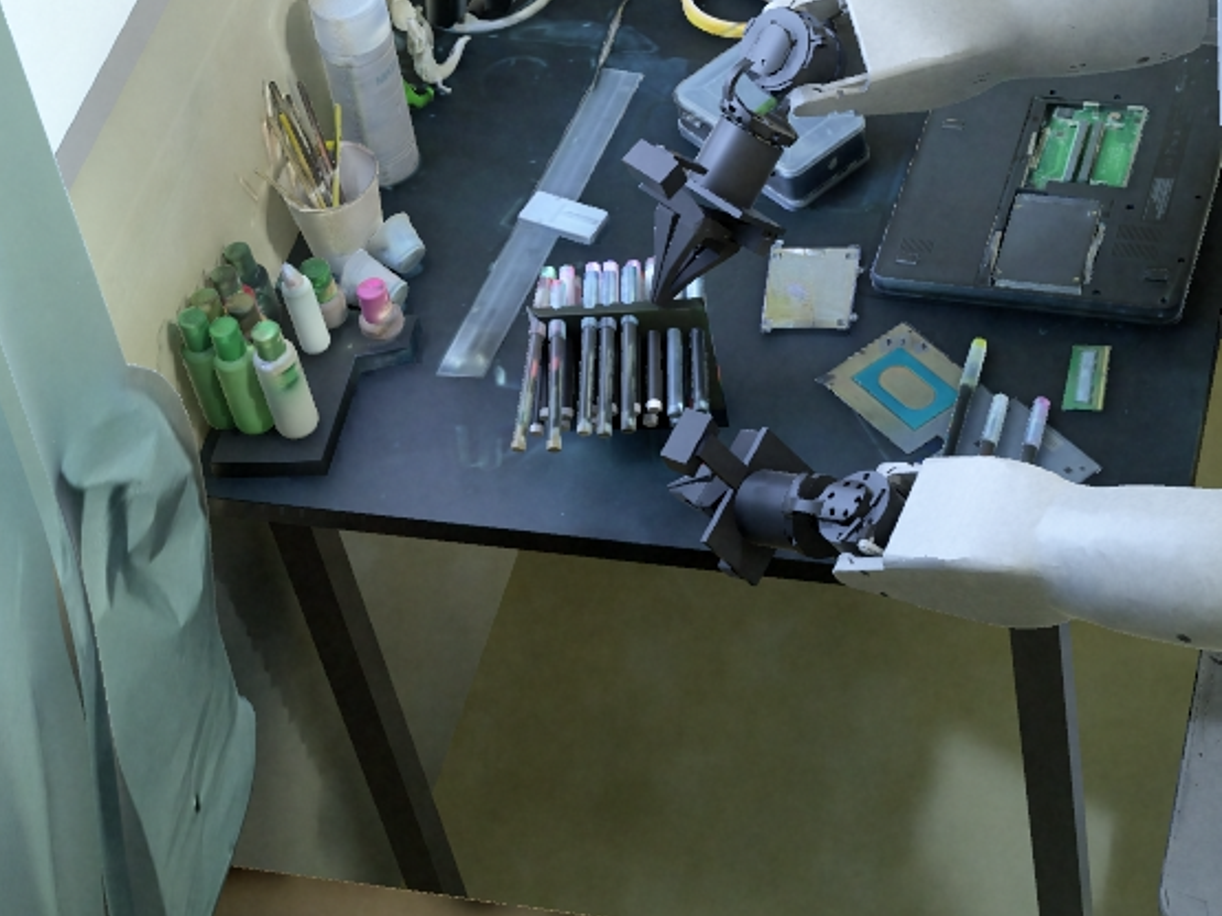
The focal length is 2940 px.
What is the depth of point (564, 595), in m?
3.290
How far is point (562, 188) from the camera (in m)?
2.629
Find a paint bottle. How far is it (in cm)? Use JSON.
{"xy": [205, 351], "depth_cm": 242.9}
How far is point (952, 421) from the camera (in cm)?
233.4
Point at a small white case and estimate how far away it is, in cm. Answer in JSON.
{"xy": [577, 230], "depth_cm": 257.7}
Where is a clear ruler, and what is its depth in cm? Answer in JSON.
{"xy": [505, 282], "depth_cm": 256.3}
